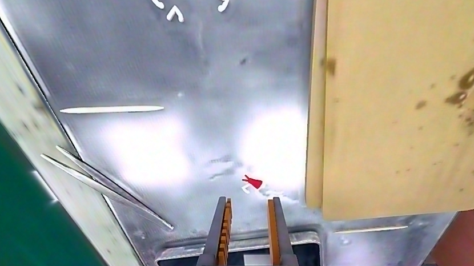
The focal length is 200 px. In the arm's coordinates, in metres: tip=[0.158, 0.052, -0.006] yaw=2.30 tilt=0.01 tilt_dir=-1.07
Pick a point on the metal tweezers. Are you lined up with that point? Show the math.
Metal tweezers: pixel (123, 195)
Going straight down, the gripper lands at: (250, 172)
Gap right in the picture ≈ -0.106 m
Gap up in the picture ≈ -0.022 m
Picture right, in the arm's axes = (cos(yaw), sin(yaw)) = (cos(2.30), sin(2.30)) = (-0.666, 0.746)
Picture up, in the arm's axes = (-sin(yaw), cos(yaw)) = (-0.746, -0.666)
Move = gap right × picture right + gap up × picture up = -0.106 × (-0.666, 0.746) + (-0.022) × (-0.746, -0.666) = (0.087, -0.064) m
Goal = tip + move = (0.158, 0.052) + (0.087, -0.064) = (0.245, -0.012) m
Length of the move = √(0.087² + (-0.064)²) = 0.108 m
Lined up (within 0.02 m)? 0.108 ≥ 0.02, so no
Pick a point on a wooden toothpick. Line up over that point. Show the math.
Wooden toothpick: pixel (127, 109)
Going straight down, the gripper lands at: (250, 172)
Gap right in the picture ≈ -0.077 m
Gap up in the picture ≈ 0.052 m
Picture right, in the arm's axes = (cos(yaw), sin(yaw)) = (cos(2.30), sin(2.30)) = (-0.666, 0.746)
Picture up, in the arm's axes = (-sin(yaw), cos(yaw)) = (-0.746, -0.666)
Move = gap right × picture right + gap up × picture up = -0.077 × (-0.666, 0.746) + 0.052 × (-0.746, -0.666) = (0.012, -0.092) m
Goal = tip + move = (0.158, 0.052) + (0.012, -0.092) = (0.170, -0.040) m
Length of the move = √(0.012² + (-0.092)²) = 0.093 m
Lined up before the move (within 0.02 m)? 0.093 ≥ 0.02, so no
